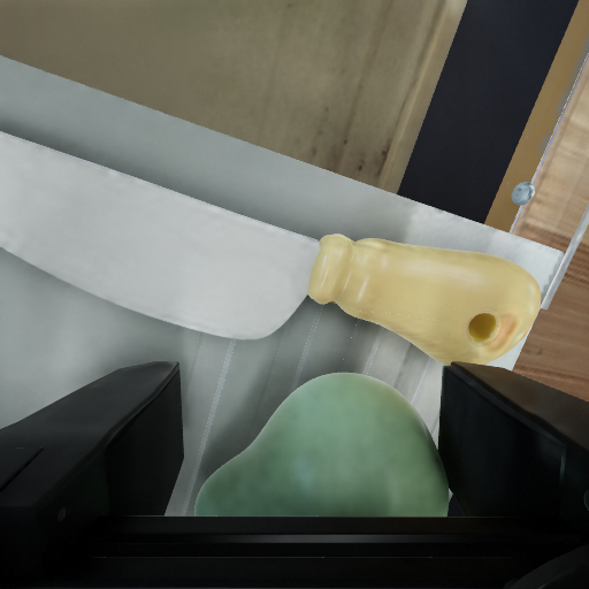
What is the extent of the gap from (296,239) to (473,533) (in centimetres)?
5.4

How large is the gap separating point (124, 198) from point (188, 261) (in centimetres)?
1.5

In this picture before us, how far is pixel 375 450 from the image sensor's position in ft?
0.229

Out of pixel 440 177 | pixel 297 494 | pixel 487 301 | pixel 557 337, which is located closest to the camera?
pixel 297 494

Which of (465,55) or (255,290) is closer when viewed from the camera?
(255,290)

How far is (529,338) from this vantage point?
0.478 feet

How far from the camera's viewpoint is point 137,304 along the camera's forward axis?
0.261 feet

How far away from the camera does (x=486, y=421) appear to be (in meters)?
0.065

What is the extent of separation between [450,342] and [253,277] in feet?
0.150

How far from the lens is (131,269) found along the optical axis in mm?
77

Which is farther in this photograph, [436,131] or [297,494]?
[436,131]

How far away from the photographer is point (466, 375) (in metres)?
0.077

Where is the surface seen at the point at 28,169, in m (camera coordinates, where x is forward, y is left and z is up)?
(0.067, 0.042, 0.020)

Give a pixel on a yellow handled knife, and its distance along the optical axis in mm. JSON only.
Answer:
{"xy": [257, 274], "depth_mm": 82}

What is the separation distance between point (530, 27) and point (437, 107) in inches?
1.76

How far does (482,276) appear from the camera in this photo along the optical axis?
0.089m

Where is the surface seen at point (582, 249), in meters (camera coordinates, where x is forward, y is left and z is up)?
(0.139, -0.095, 0.015)

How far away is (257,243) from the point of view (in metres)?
0.080
